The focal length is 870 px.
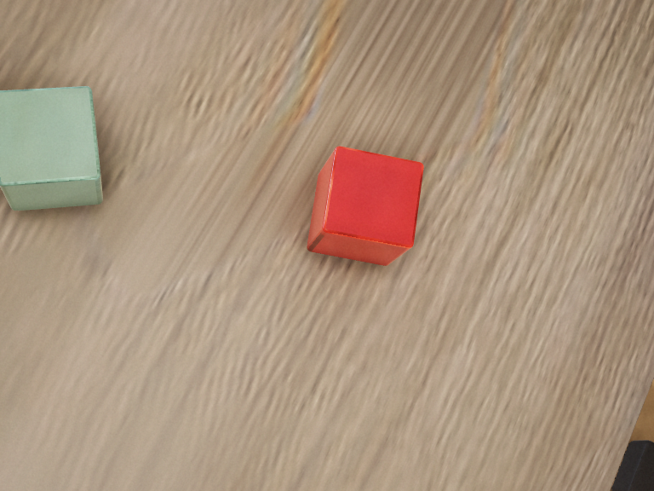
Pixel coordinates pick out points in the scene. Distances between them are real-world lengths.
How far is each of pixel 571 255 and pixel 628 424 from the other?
6.3 centimetres

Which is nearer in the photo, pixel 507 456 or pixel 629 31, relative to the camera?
pixel 507 456

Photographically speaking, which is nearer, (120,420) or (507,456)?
(120,420)

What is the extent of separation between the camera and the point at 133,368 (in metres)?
0.28

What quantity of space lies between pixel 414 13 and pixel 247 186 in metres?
0.10

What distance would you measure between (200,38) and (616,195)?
0.16 meters

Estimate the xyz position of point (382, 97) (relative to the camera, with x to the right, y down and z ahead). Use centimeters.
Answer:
(2.0, -5.4, 31.6)

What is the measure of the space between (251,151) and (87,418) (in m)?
0.10

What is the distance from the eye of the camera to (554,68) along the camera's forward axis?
0.33m

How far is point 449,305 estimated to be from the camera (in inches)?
11.95

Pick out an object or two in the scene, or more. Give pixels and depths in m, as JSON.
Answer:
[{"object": "red cube", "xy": [368, 211], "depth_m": 0.274}, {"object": "green block", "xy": [29, 167], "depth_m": 0.255}]

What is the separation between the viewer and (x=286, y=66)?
1.021ft

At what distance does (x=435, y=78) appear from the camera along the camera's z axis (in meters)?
0.32

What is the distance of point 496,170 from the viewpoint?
0.32 meters

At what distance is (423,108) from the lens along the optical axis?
31.9 cm

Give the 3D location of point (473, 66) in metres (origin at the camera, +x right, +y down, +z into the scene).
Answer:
(0.055, -0.068, 0.327)

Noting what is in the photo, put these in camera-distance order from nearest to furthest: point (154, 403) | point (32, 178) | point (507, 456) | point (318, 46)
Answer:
point (32, 178) → point (154, 403) → point (507, 456) → point (318, 46)

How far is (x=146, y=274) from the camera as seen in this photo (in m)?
0.28
